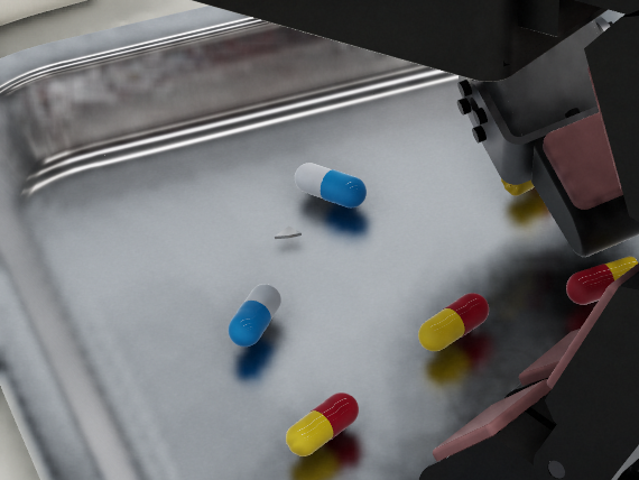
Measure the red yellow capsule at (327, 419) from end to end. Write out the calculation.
Real size ~ 1.8 cm
Edge pixels: (289, 448), (355, 399)
Size in the image = sqrt((355 - 289)**2 + (448 - 399)**2) = 82 px
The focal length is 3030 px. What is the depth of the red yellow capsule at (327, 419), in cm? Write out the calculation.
Distance = focal length * real size / size in the image = 3030 * 1.8 / 82 = 66.5 cm
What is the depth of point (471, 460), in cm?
60.4
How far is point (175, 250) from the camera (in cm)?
71.5
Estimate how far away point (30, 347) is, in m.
0.648
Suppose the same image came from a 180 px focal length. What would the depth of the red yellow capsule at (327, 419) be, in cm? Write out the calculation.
Distance = focal length * real size / size in the image = 180 * 1.8 / 82 = 4.0 cm
